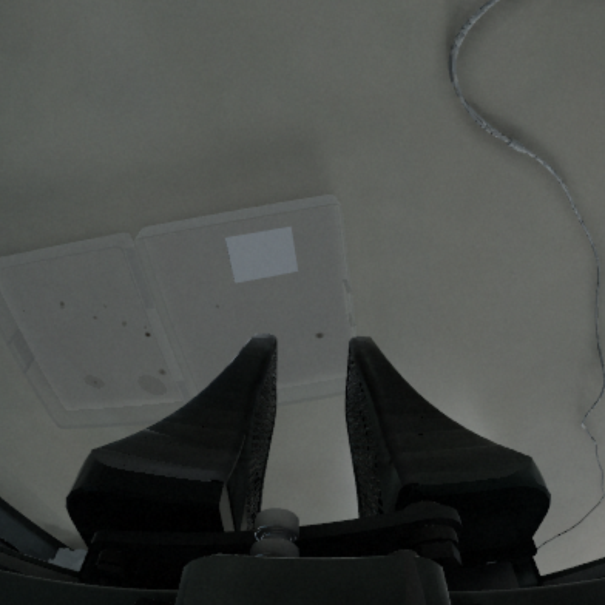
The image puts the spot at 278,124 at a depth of 17 centimetres.
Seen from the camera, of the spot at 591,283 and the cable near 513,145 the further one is the spot at 591,283.
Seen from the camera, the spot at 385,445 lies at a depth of 7 centimetres.
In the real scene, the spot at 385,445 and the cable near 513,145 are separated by 17 centimetres, point to point.
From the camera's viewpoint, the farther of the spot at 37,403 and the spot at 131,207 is the spot at 37,403.
